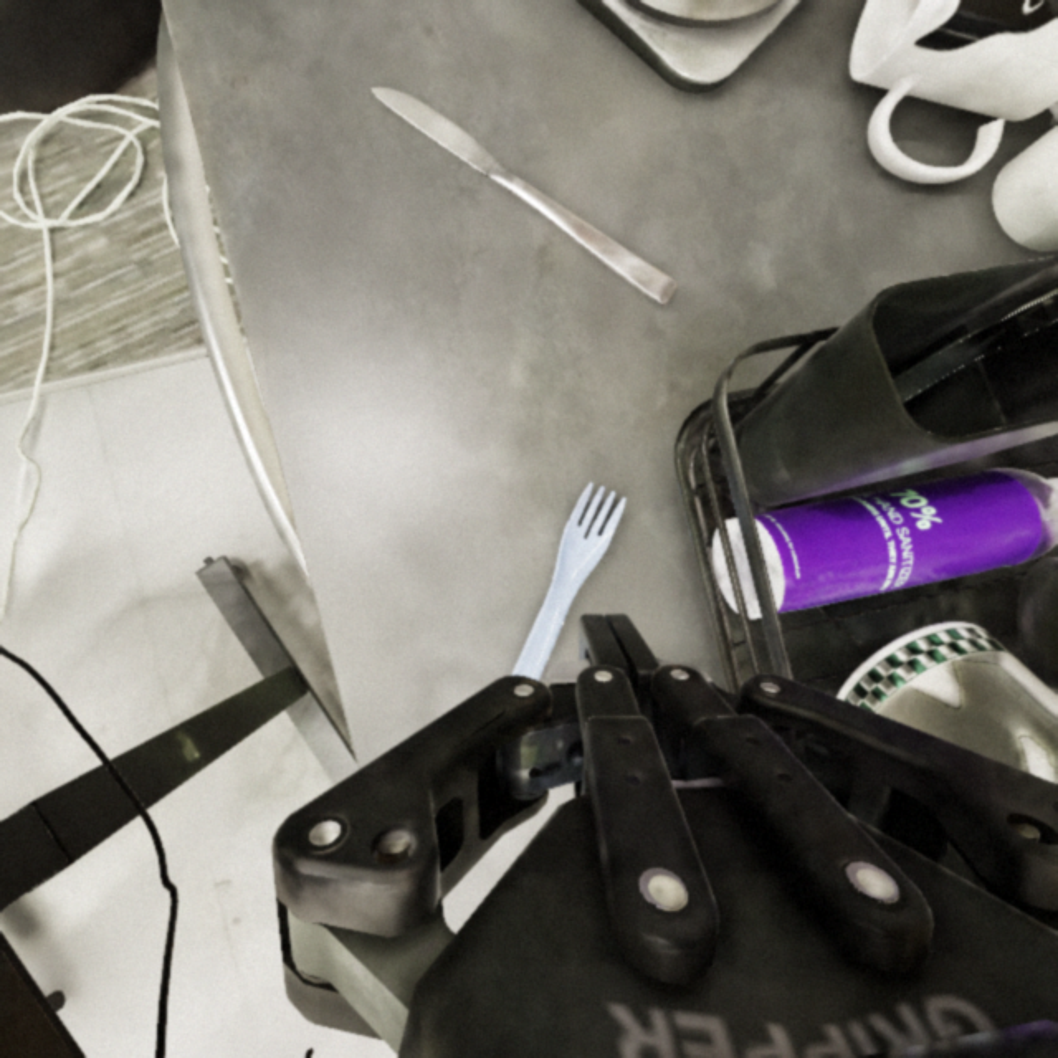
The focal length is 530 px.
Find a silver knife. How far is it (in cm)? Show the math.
Pixel: (657, 281)
Edge pixels: (378, 87), (672, 296)
Size in pixels = sqrt((672 - 378)^2 + (296 - 87)^2) = 361 px
Real size: about 21.9 cm
Distance = focal length * real size / size in pixels = 530 * 21.9 / 361 = 32.2 cm
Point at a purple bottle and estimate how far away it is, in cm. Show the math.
Pixel: (976, 518)
Edge pixels: (902, 486), (922, 584)
Size in pixels = sqrt((922 - 902)^2 + (584 - 486)^2) = 100 px
Real size: about 4.6 cm
Distance = focal length * real size / size in pixels = 530 * 4.6 / 100 = 24.4 cm
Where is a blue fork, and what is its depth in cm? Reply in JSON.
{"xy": [566, 572], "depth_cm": 31.0}
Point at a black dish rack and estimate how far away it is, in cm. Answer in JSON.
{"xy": [744, 501], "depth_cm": 19.3}
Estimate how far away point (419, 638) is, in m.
0.305
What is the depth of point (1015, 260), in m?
0.343
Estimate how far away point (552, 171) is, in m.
0.327
